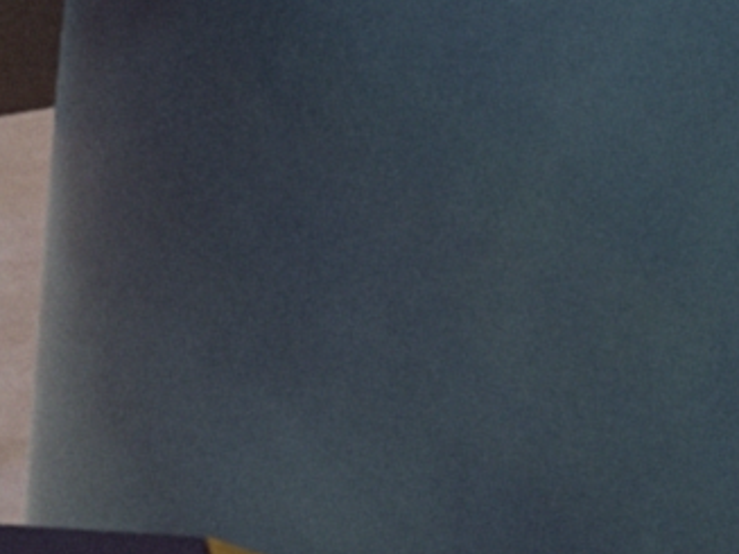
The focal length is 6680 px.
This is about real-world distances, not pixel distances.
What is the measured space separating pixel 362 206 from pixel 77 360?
43mm

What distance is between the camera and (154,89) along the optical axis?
1.338 ft

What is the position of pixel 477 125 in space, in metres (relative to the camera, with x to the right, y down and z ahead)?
(0.006, -0.009, 0.386)

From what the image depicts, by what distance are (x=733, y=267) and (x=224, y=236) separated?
3.6 centimetres

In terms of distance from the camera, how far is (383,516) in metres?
0.411

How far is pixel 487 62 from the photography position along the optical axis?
38.2cm

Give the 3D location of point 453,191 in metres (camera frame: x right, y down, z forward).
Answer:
(0.005, -0.005, 0.390)

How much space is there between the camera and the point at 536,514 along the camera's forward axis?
40.5cm

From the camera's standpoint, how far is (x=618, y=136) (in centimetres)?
38.2

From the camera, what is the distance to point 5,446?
22.54 inches

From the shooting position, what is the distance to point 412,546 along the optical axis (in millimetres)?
411

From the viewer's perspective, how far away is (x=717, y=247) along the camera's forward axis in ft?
1.267

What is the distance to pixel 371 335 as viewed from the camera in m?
0.401

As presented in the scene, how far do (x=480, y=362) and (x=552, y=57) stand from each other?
0.026 m

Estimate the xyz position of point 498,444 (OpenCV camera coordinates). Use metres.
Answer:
(0.008, 0.010, 0.402)
